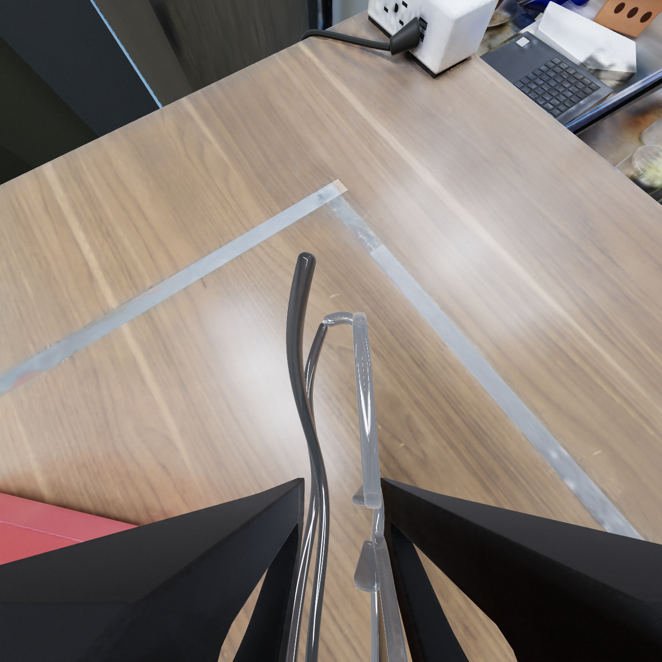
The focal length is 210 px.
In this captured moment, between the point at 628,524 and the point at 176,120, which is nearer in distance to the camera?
the point at 628,524

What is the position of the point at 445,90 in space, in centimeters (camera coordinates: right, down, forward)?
(14.0, -29.3, 26.2)

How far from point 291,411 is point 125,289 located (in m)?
0.202

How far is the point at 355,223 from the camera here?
0.224 m

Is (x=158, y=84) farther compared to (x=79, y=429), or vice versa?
(x=158, y=84)

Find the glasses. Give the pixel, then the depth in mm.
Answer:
(384, 598), 53 mm

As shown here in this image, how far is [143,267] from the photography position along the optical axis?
21.5 cm

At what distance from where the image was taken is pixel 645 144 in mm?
402

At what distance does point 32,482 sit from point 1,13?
4.679 feet

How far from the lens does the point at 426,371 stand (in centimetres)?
19.0

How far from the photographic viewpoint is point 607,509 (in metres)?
0.166

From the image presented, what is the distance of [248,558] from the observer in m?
0.031

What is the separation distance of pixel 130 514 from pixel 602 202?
52.8 cm

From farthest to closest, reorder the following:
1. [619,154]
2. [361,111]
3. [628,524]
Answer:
[619,154] → [361,111] → [628,524]

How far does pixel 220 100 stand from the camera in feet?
0.861

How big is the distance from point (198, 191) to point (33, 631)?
0.307 metres

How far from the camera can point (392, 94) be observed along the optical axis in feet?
0.858

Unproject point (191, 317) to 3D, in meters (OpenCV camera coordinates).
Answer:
(-0.132, -0.013, 0.203)
